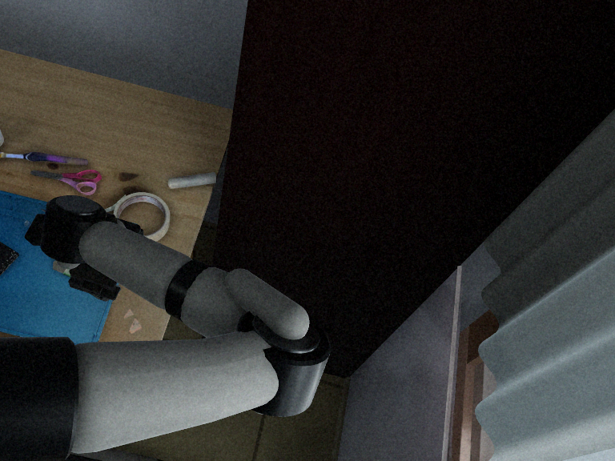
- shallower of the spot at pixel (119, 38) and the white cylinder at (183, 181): the white cylinder at (183, 181)
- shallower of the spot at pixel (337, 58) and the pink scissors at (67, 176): the spot at pixel (337, 58)
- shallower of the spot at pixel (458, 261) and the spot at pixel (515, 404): the spot at pixel (515, 404)
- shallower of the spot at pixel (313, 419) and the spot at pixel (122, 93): the spot at pixel (122, 93)
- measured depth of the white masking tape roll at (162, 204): 109.1 cm
